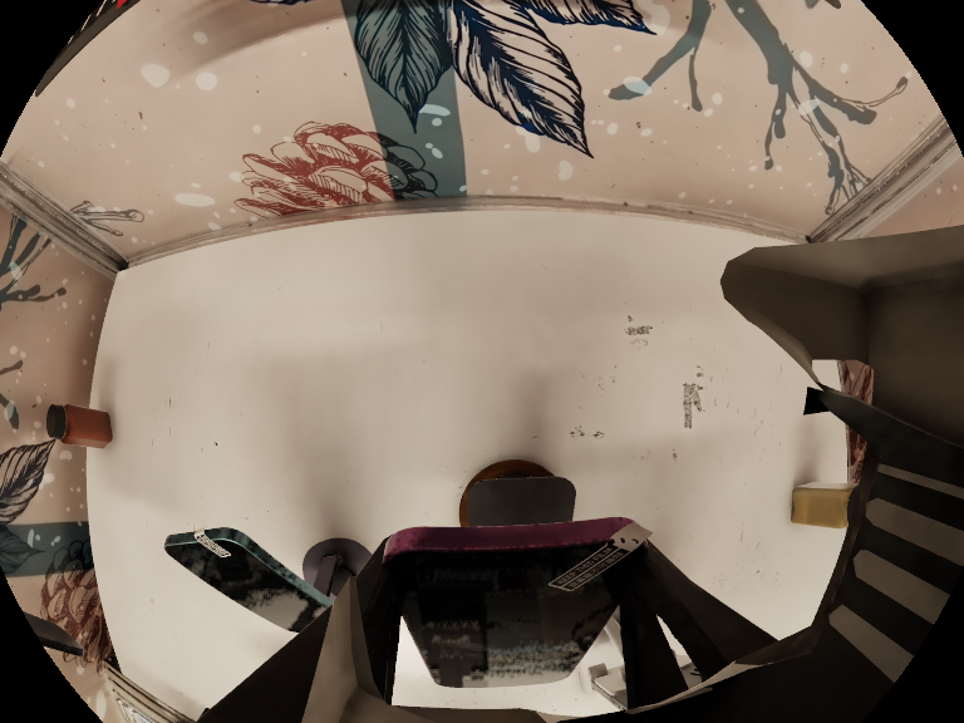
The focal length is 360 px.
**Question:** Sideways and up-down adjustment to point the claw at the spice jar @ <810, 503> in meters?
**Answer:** Right: 0.344 m / down: 0.151 m

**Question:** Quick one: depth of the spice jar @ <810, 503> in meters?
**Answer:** 0.252 m

